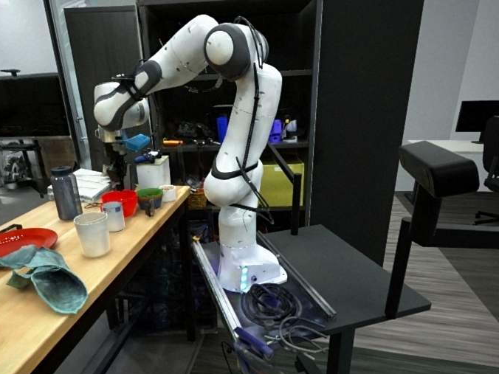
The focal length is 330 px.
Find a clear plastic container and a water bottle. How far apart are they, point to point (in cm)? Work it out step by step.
Clear plastic container: pixel (88, 215), depth ≈ 104.3 cm
Water bottle: pixel (63, 196), depth ≈ 125.2 cm
Offset in the image plane ≈ 18.9 cm
Depth offset = 125.2 − 104.3 = 20.9 cm
Distance = √(offset in the image plane² + depth offset²) = √(18.9² + 20.9²) = 28.2 cm
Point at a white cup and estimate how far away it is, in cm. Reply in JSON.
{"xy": [91, 237], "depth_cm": 97.9}
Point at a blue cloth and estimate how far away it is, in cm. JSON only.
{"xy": [66, 291], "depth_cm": 84.1}
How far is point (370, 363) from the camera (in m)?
1.828
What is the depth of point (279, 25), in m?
2.050
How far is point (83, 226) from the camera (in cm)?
96.1
